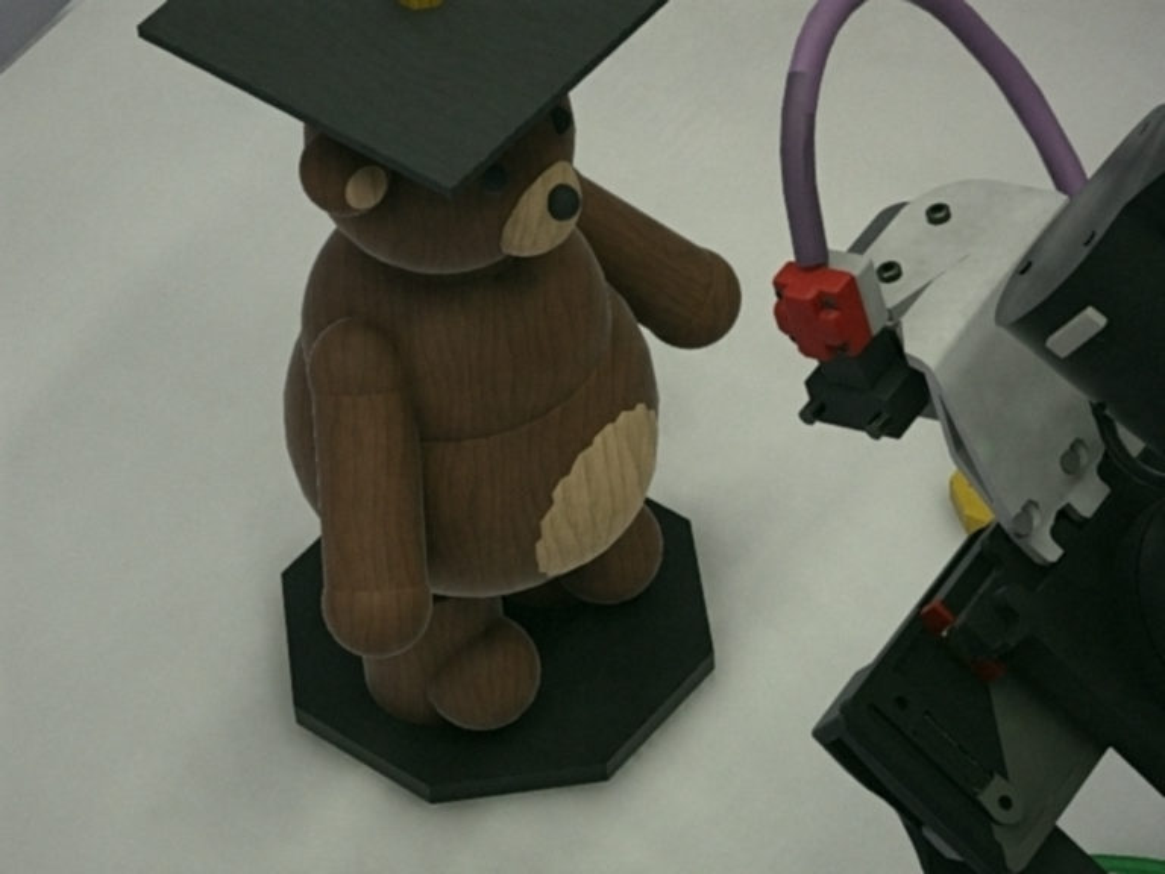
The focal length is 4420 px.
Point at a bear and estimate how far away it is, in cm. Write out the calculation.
Position in the image: (455, 475)
Endpoints: (285, 434), (656, 459)
Size in pixels = √((656 − 285)² + (459 − 434)²) = 372 px
True size ≈ 10.3 cm
Depth = focal length × true size ÷ size in pixels = 4420 × 10.3 ÷ 372 = 122.4 cm
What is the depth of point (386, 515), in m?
1.182
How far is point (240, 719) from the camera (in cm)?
130.0
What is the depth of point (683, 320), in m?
1.254
